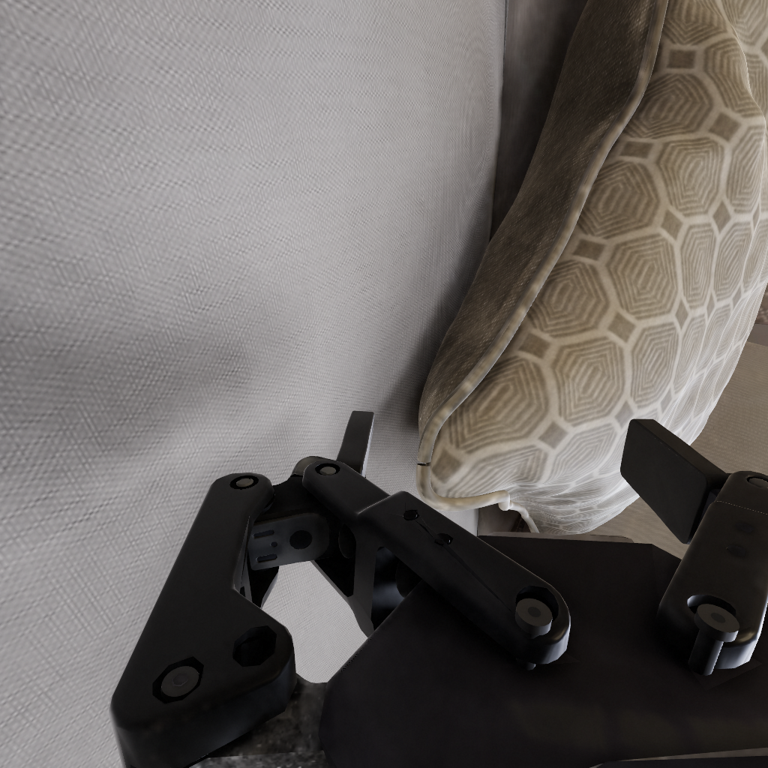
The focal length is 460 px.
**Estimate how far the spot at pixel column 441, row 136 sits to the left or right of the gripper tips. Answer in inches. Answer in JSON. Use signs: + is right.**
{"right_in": -0.6}

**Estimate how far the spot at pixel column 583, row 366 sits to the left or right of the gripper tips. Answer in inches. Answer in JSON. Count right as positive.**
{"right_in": 2.1}

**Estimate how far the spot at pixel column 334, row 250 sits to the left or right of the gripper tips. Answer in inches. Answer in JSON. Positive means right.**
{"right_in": -2.3}

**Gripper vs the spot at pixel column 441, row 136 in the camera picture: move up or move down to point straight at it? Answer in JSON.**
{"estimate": "up"}

